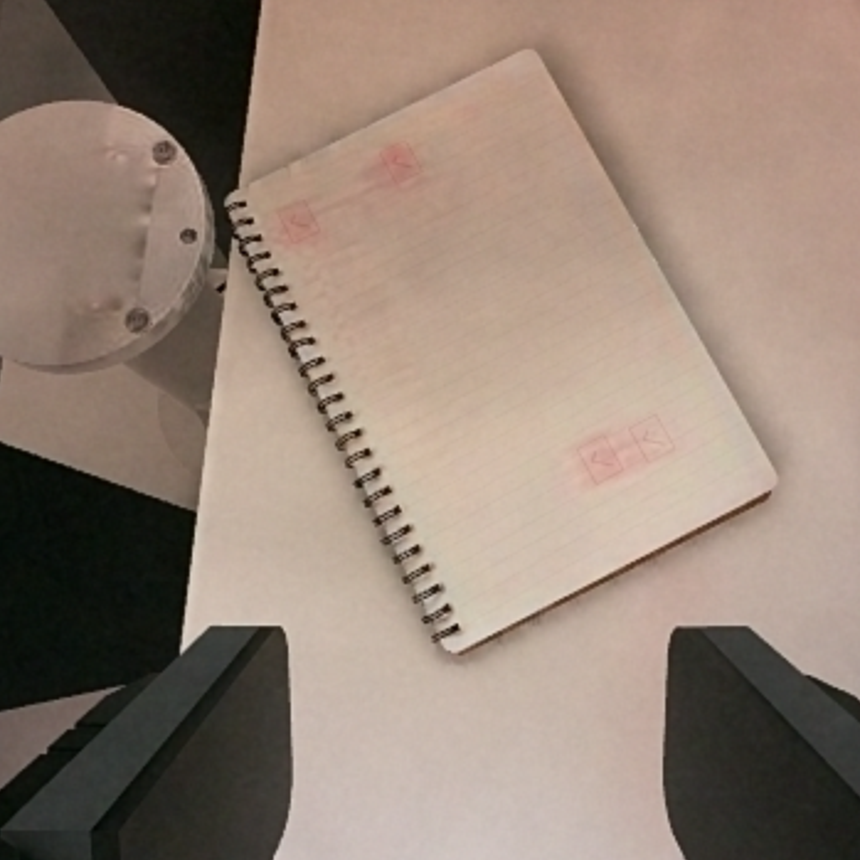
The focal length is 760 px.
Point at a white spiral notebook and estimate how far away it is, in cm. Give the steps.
Pixel: (449, 385)
Edge pixels: (381, 121), (613, 576)
Size in the image = √((613 − 381)² + (576 − 121)²) = 511 px
True size ≈ 21.1 cm
Depth = focal length × true size ÷ size in the image = 760 × 21.1 ÷ 511 = 31.4 cm
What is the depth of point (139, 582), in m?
0.564
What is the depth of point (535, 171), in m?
0.316
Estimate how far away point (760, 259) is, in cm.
31.7
